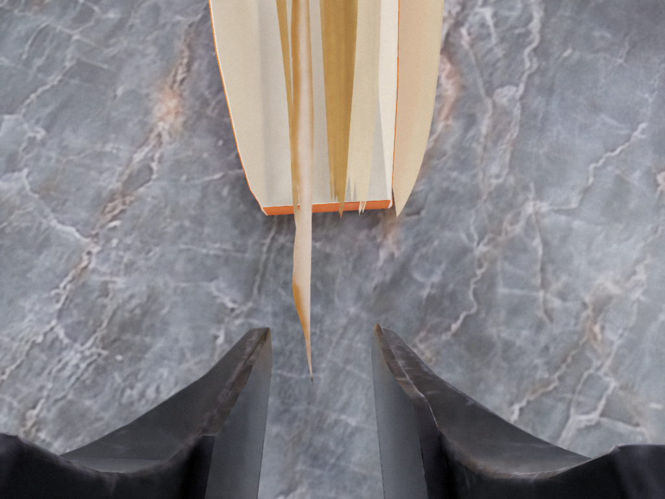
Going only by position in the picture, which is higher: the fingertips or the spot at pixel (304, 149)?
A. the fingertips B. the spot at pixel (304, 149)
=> B
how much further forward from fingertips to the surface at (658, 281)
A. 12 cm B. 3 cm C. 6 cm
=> C
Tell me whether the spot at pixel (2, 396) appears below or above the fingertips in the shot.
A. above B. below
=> B
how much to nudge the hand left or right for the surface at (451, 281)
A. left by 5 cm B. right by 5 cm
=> B
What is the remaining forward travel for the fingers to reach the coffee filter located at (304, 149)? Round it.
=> 3 cm.
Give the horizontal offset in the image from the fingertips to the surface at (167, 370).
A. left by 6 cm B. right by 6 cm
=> A
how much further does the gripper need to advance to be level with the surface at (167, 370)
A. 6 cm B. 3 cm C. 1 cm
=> B
